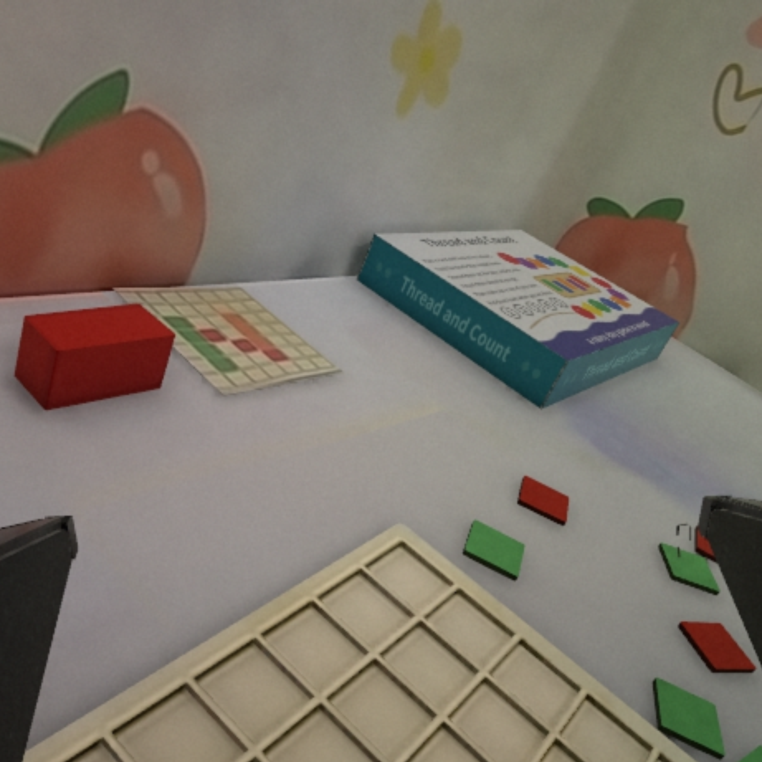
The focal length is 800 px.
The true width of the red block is 3.8 centimetres.
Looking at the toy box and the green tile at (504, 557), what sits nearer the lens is the green tile.
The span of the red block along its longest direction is 6.3 centimetres.
